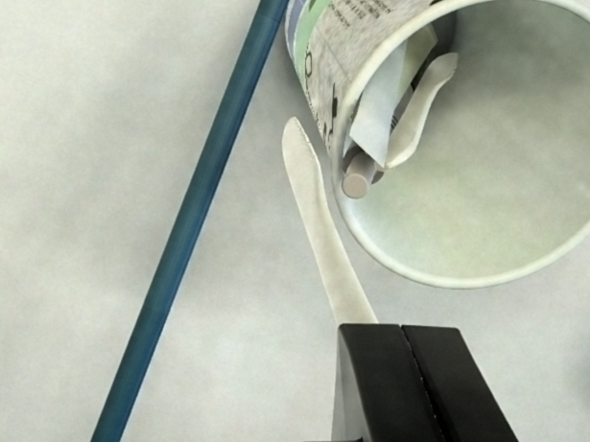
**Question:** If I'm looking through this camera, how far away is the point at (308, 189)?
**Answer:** Its depth is about 24.9 centimetres.

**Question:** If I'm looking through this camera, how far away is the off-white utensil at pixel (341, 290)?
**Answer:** Its depth is about 20.4 centimetres.

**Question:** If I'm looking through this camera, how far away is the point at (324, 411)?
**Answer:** Its depth is about 55.6 centimetres.

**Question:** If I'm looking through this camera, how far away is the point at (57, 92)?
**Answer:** Its depth is about 47.1 centimetres.

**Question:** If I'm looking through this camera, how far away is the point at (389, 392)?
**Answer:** Its depth is about 15.1 centimetres.

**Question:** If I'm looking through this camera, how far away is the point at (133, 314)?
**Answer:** Its depth is about 51.6 centimetres.

